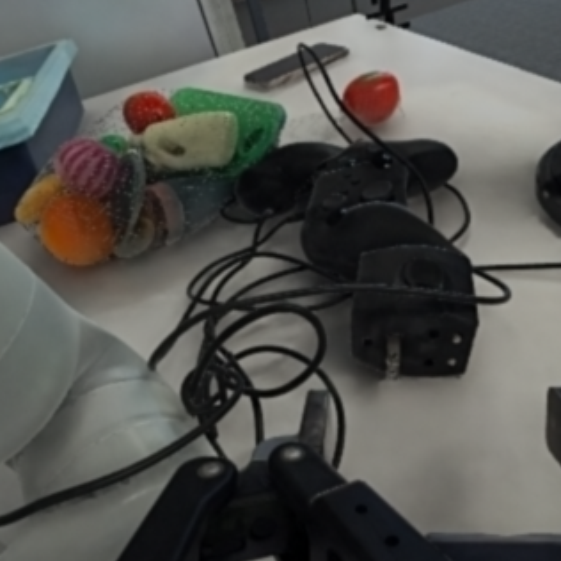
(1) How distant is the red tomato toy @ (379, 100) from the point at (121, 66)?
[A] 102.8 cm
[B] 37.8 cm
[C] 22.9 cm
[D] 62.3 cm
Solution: D
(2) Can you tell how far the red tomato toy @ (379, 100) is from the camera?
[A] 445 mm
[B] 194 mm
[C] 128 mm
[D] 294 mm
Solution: A
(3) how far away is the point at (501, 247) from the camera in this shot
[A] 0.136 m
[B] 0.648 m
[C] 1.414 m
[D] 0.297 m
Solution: D
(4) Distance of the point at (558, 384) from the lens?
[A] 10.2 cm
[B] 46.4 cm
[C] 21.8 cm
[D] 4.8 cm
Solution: C
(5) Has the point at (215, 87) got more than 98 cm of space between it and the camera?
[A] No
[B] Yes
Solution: A
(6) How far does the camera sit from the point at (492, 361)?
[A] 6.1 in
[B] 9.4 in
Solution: B
